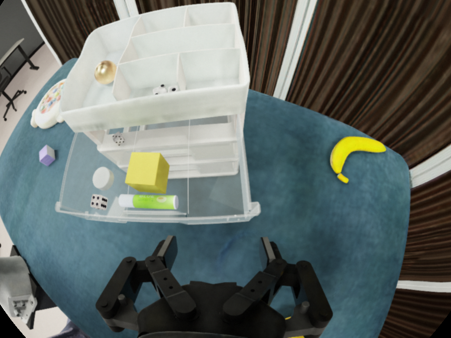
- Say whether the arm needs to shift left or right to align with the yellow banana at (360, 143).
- Right.
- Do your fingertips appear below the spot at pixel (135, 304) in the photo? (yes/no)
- No.
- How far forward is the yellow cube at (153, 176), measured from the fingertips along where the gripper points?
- 0.8 cm.
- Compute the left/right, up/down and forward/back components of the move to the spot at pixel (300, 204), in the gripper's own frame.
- 14.4 cm right; 2.4 cm down; 14.8 cm forward.
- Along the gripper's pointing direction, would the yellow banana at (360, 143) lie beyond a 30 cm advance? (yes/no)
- No.
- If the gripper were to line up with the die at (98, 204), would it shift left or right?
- Left.
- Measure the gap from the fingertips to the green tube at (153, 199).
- 7.9 cm.
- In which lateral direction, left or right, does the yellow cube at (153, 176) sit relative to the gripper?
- Left.
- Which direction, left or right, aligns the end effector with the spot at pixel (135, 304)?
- Left.
